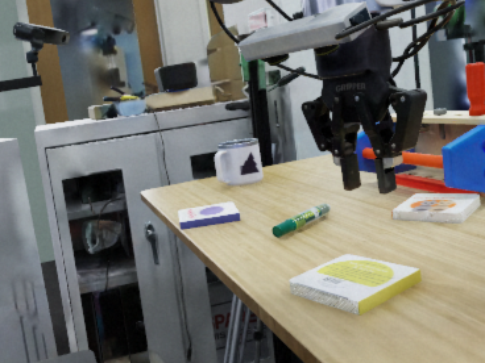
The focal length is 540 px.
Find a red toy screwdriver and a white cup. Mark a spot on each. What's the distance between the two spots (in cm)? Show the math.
Red toy screwdriver: at (471, 72), depth ≈ 79.5 cm
White cup: at (239, 154), depth ≈ 113.4 cm
Difference in the image plane ≈ 32.2 cm
Depth difference = 113.4 - 79.5 = 33.9 cm
Straight-line distance = √(difference in the image plane² + depth difference²) = √(32.2² + 33.9²) = 46.8 cm
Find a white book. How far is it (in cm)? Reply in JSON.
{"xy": [340, 288], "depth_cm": 52.6}
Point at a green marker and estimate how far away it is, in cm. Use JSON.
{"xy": [316, 211], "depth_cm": 80.7}
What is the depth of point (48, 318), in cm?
174.5
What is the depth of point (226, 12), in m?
2.219
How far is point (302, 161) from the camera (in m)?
1.341
